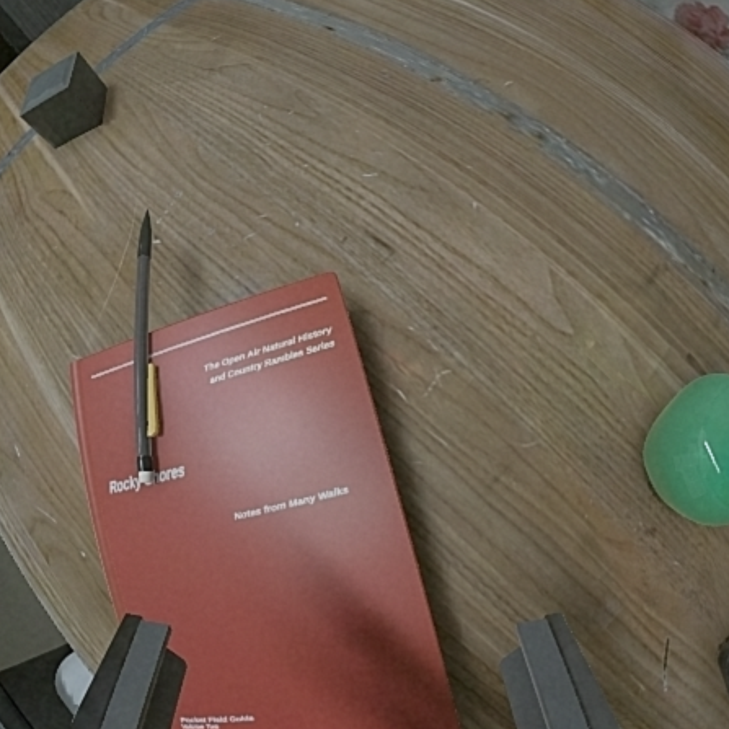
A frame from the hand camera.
To aim the arm at the mechanical pencil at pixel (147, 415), jog it 94 mm to the left and 2 mm up.
The Euclidean distance from the gripper fingertips to the red book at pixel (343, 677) is 101 mm.
The side-to-side move that centers the gripper on the small grey block is 231 mm to the left.
Depth aside, aligning with the spot at pixel (591, 35) needs a move of 211 mm to the right and 263 mm up.
Seen from the hand camera, aiming at the small grey block calls for a shift up.
The three-part move needed to put the fingertips on the spot at pixel (596, 656) is 141 mm to the right, 117 mm down and 39 mm forward.
